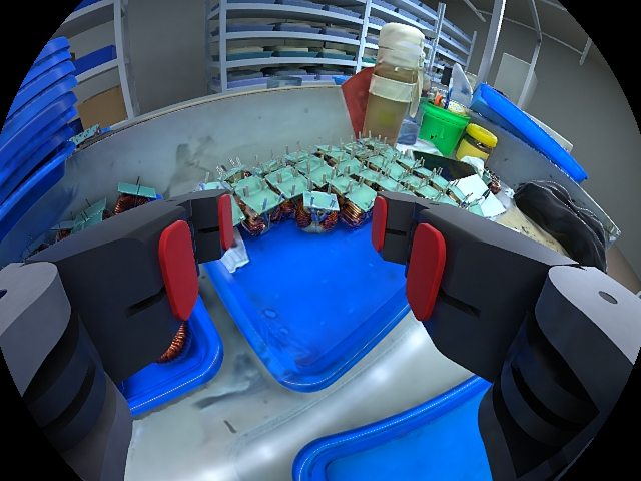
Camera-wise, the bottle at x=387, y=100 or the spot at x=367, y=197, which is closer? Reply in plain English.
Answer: Pretty sure it's the spot at x=367, y=197.
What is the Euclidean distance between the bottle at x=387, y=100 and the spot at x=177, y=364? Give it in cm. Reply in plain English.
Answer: About 43.3 cm.
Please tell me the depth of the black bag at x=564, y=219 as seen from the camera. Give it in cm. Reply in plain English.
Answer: Depth: 25.8 cm.
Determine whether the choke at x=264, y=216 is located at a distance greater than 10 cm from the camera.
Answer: yes
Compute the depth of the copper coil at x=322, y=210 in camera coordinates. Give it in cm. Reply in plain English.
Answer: 22.8 cm or so.
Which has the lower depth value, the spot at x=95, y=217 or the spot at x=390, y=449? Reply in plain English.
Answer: Pretty sure it's the spot at x=390, y=449.
